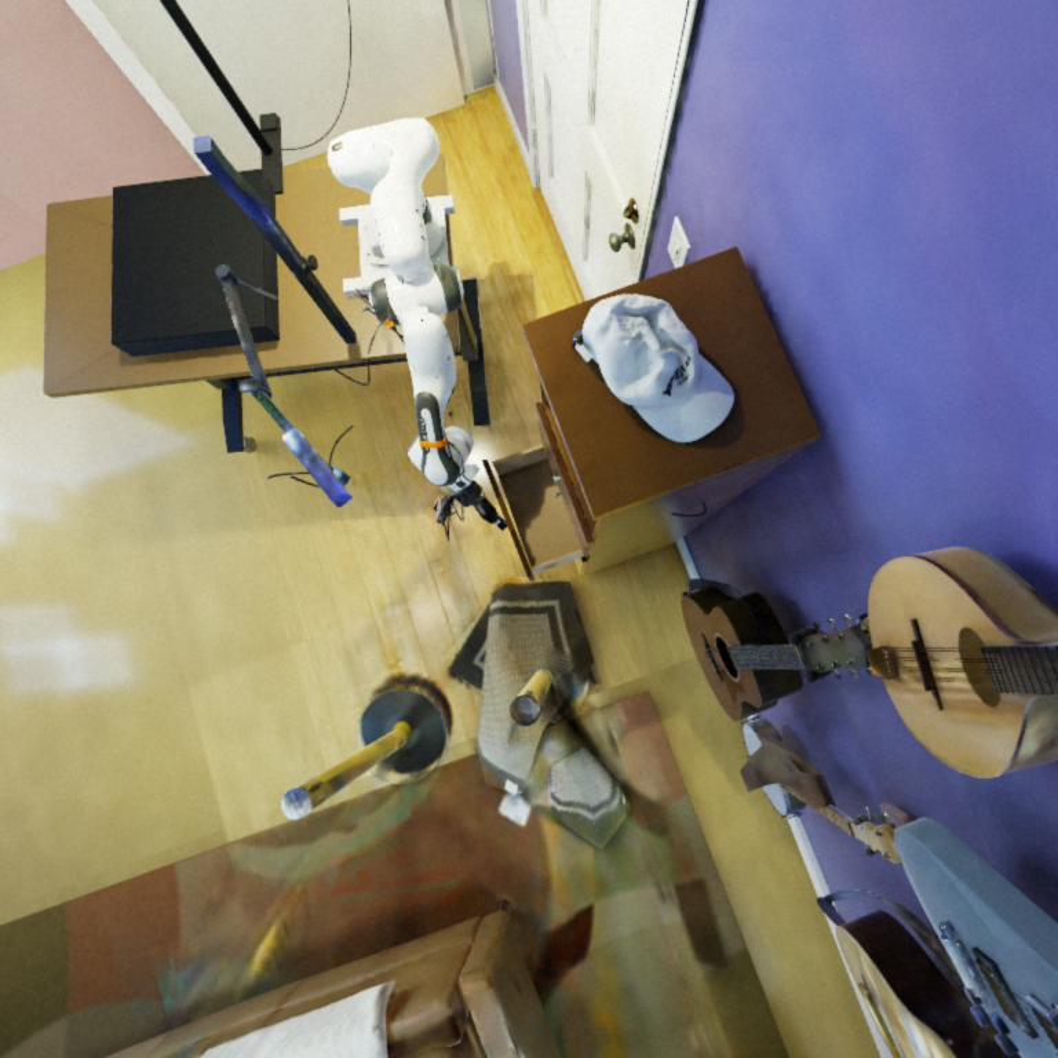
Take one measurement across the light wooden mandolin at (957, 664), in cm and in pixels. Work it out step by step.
Physical size ≈ 27.1 cm
Edges: (957, 547), (957, 770)
Size in pixels = 770 - 547 = 223 px
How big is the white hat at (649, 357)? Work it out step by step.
Physical size ≈ 27.9 cm
Edges: (600, 301), (712, 429)
Size in pixels = √((712 - 600)² + (429 - 301)²) = 170 px
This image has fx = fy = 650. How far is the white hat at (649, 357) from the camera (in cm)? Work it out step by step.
Depth = focal length × physical size / size in pixels = 650 × 27.9 / 170 = 106.7 cm
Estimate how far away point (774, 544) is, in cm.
153.9
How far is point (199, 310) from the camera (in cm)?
178.0
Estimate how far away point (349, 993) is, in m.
1.998
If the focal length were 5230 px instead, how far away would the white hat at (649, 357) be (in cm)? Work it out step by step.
Depth = focal length × physical size / size in pixels = 5230 × 27.9 / 170 = 858.3 cm
